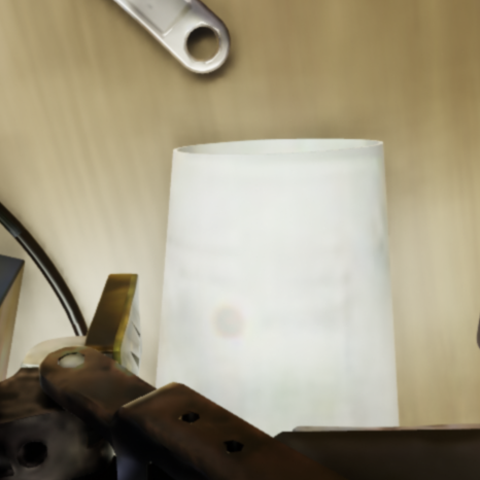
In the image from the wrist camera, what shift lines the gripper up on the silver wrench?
34 mm left, then 65 mm up
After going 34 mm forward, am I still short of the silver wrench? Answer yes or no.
yes
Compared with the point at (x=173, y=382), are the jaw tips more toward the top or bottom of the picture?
top
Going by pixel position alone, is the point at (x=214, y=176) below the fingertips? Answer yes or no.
no
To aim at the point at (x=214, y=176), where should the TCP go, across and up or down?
23 mm left, then 27 mm up
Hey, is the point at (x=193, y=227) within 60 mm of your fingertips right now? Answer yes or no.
yes
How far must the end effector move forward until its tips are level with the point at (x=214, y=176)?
6 mm
